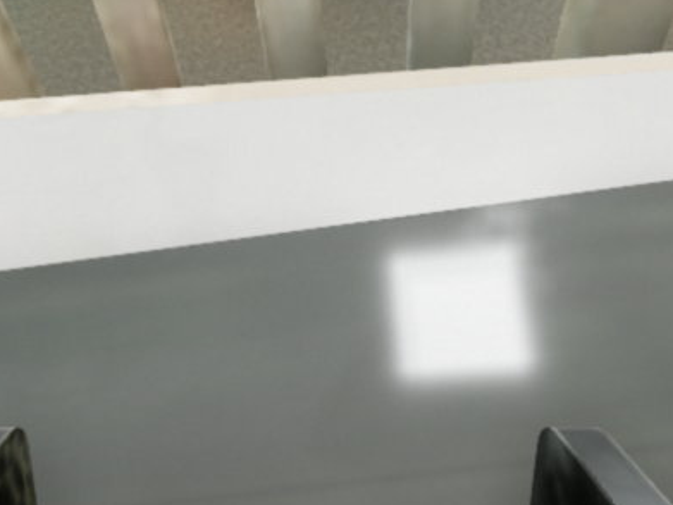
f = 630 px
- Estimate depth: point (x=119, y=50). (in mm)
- 260 millimeters
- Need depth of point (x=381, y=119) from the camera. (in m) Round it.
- 0.18 meters
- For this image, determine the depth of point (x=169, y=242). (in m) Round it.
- 0.16 meters
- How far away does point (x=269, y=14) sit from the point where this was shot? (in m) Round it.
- 0.26 meters
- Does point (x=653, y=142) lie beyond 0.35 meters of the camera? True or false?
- False
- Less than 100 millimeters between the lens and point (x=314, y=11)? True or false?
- False
